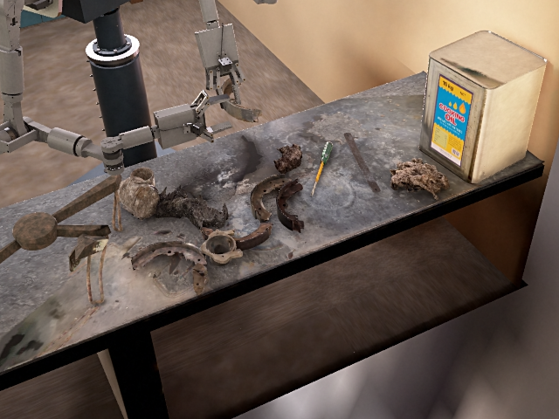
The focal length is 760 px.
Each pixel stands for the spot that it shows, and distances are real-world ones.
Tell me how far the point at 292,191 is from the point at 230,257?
1.124 feet

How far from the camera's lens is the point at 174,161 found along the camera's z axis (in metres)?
2.370

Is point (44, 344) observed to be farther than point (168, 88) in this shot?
No

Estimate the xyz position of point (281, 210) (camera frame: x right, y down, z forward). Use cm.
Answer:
(0.6, 0.4, 214.6)

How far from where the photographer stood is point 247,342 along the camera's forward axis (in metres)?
2.491

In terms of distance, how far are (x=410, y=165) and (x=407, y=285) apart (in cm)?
58.0

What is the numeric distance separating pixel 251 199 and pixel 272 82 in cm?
162.2

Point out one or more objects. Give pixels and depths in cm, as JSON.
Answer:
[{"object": "silver oil tin", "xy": [478, 113], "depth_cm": 208.6}, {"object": "rusty brown brake shoe", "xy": [286, 191], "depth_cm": 221.0}, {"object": "rusty metal stand", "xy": [45, 232], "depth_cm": 186.5}]

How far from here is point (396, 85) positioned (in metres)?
2.655

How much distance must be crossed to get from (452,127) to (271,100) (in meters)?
1.498

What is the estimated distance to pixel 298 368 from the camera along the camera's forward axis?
7.894 ft

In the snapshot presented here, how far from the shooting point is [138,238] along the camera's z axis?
6.918 feet

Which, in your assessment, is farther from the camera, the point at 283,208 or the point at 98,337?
the point at 283,208

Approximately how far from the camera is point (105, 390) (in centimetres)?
236.3

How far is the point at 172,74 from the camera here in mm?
3779

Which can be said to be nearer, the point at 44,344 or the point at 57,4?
the point at 44,344

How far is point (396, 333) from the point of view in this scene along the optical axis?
2.504 meters

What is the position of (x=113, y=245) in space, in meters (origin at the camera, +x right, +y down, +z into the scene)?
(-0.460, 0.101, 2.090)
